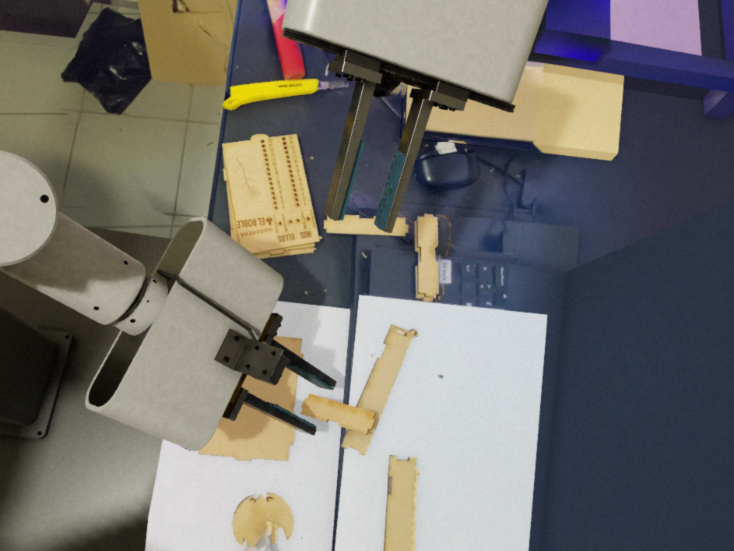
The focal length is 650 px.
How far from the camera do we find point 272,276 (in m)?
0.544

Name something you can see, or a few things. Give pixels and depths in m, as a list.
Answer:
- tan wooden strip (353, 422): 0.599 m
- round tan wooden disc (245, 527): 0.592 m
- yellow utility knife (314, 84): 0.755 m
- engraved wooden panel (260, 160): 0.715 m

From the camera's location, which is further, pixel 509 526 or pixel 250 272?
pixel 509 526

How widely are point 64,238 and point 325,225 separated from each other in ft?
0.988

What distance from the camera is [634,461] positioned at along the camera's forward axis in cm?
51.5

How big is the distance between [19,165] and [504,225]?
1.612 feet

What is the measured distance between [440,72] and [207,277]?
22.9cm

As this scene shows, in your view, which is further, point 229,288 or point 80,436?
point 80,436

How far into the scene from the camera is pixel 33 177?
347 millimetres

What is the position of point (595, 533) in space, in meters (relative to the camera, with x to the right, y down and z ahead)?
(0.187, 0.211, 0.529)

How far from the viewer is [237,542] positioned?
587 mm

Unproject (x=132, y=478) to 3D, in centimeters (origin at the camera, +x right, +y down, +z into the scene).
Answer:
(-37.3, 32.3, 104.3)

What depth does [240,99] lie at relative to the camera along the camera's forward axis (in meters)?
0.739

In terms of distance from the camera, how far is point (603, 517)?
1.727 ft

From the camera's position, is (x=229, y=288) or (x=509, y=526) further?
(x=509, y=526)

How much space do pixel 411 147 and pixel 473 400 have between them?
288mm

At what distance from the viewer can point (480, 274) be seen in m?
0.671

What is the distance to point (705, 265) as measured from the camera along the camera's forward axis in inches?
20.18
